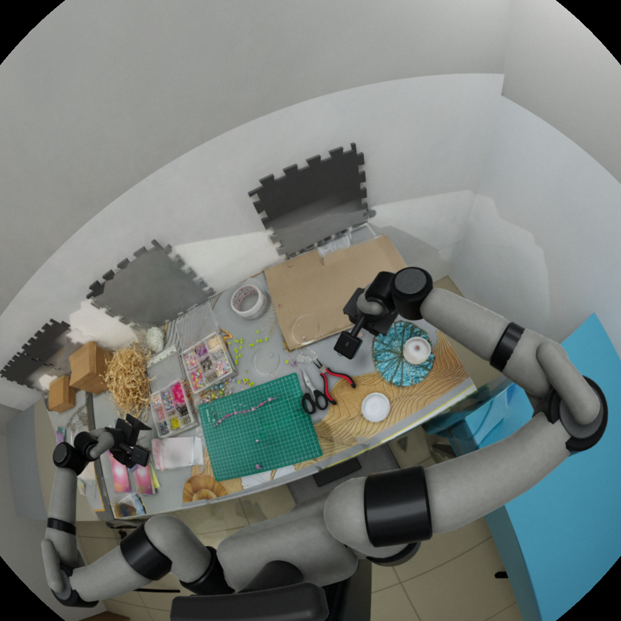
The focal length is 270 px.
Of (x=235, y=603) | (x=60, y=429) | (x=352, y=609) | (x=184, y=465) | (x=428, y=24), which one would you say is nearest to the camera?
(x=235, y=603)

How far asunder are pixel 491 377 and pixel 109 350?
174.2cm

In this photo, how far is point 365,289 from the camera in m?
0.49

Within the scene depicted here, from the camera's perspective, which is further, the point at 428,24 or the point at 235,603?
the point at 428,24

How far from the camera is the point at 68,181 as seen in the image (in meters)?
0.37

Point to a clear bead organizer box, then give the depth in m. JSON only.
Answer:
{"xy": [162, 373], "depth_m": 0.756}

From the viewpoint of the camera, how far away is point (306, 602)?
0.438 feet

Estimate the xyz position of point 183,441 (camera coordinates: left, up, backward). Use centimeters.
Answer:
(35.8, -36.9, -64.8)

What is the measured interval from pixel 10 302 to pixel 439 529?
110.0 centimetres

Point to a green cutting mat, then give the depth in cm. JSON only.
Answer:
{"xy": [285, 429], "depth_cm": 61.8}

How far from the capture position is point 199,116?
412 millimetres

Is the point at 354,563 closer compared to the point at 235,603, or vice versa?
the point at 235,603

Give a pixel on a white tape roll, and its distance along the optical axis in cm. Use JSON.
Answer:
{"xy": [253, 309], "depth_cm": 73.1}

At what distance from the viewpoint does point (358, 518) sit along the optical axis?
0.20 metres

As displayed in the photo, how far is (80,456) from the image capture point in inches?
14.94

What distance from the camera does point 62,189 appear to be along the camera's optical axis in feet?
1.22

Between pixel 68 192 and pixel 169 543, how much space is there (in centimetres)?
68.4

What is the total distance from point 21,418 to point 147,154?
1.68m

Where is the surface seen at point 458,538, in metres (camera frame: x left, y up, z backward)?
(-0.729, -1.123, -0.864)

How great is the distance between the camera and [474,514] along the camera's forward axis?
17.4 cm
